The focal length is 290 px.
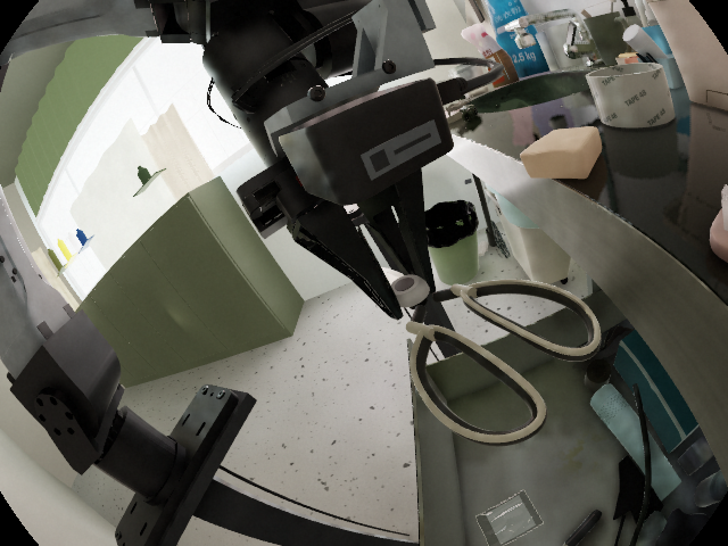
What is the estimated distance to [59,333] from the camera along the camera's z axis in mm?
110

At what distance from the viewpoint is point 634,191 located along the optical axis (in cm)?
10.4

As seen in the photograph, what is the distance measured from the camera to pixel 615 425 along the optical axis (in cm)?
20.3

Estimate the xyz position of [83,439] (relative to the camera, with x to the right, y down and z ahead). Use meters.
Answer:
(-0.177, 0.105, 0.101)

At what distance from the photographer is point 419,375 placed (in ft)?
0.38

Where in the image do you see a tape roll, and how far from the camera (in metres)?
(621,88), 0.128 metres

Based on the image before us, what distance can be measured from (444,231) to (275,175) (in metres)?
1.06

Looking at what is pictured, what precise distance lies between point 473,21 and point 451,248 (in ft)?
2.94

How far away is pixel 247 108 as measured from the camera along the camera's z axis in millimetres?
123

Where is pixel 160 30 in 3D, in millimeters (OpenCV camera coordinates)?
(-139, -167, 115)

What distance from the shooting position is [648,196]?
9.5cm

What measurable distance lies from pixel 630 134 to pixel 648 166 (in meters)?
0.06

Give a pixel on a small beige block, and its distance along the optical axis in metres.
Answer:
(581, 147), 0.126 metres

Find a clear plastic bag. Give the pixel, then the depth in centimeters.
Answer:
(526, 519), 20.4 centimeters

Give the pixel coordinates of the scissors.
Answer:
[402,286]

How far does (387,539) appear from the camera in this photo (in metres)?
0.33

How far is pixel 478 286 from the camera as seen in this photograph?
14.0cm

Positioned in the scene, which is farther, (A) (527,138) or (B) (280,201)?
(A) (527,138)

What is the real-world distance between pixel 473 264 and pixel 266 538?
1.20 metres

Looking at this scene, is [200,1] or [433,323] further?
[433,323]

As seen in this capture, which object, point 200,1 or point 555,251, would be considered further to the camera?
point 555,251
